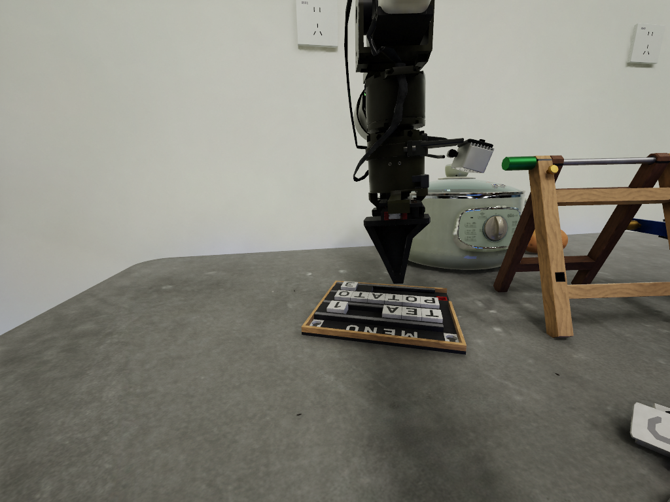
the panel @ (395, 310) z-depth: 33 cm
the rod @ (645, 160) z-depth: 31 cm
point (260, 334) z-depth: 31 cm
